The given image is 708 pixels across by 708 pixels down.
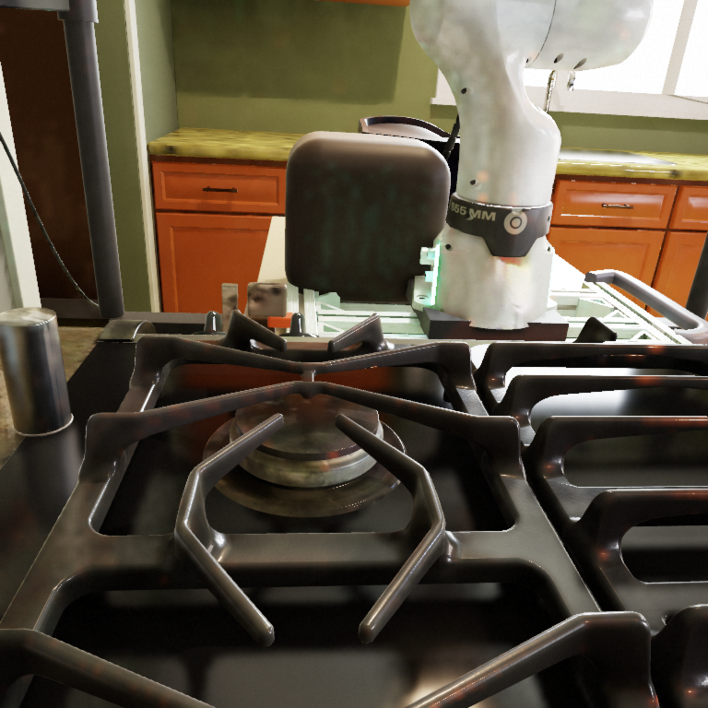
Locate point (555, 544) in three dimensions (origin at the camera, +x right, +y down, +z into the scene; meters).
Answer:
(0.090, 0.085, 0.270)

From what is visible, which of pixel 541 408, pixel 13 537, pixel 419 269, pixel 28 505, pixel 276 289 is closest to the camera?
pixel 13 537

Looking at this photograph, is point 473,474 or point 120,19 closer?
point 473,474

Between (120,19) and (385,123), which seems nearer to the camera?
(385,123)

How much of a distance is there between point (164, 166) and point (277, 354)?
1.691 meters

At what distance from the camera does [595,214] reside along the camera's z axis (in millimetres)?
2132

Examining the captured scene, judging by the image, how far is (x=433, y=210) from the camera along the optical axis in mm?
824

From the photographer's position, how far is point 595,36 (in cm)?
61.0

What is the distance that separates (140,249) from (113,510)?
1.776 meters

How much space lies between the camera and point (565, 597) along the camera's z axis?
0.794ft

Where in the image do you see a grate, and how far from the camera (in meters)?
(226, 562), 0.249 meters

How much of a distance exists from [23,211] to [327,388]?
919 mm

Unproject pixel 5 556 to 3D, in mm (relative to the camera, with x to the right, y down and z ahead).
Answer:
(-162, 94, 281)

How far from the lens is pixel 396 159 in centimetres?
79.8

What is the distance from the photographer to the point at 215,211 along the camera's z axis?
6.648 feet

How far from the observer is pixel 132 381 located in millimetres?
389

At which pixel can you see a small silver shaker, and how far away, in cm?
[23, 336], 34.7 cm

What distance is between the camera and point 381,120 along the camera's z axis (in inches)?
45.23

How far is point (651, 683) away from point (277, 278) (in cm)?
87.8
